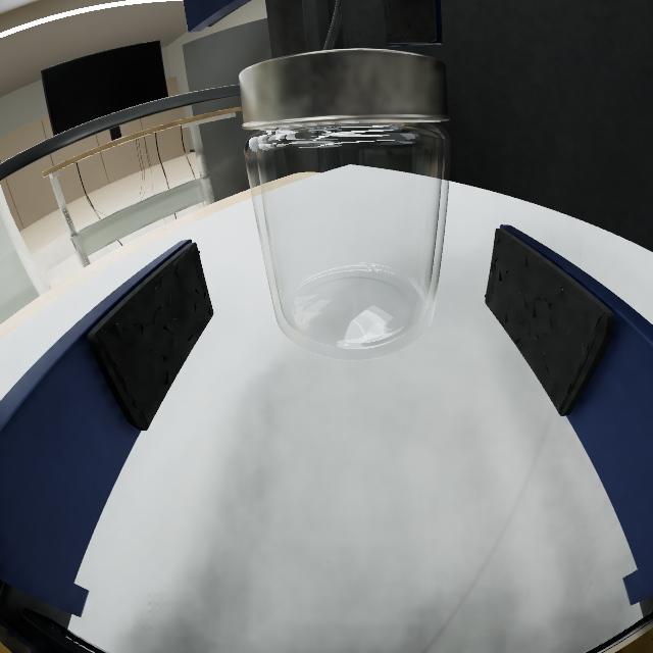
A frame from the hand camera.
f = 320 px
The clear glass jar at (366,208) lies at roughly 3.3 inches from the camera.
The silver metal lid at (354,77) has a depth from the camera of 2.4 inches.
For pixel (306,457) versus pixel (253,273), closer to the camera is pixel (306,457).
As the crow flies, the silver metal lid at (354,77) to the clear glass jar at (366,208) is 1.4 inches.
